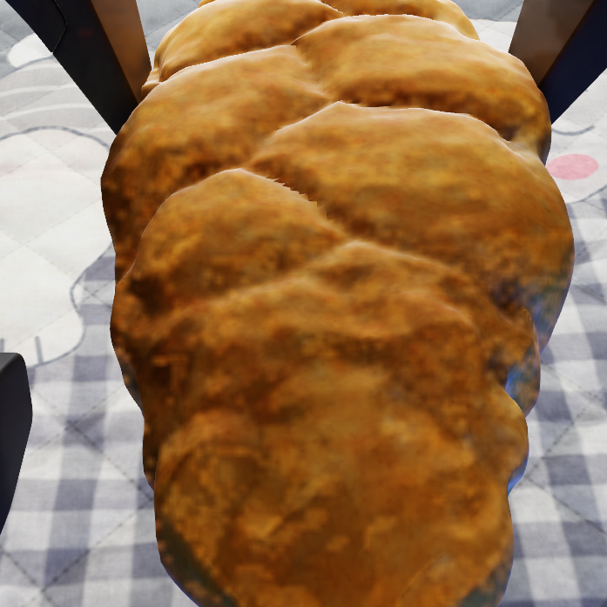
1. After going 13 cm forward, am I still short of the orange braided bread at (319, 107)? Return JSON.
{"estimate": false}
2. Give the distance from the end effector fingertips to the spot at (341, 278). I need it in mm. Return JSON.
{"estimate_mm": 17}
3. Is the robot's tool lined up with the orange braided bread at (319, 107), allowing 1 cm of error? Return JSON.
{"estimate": false}
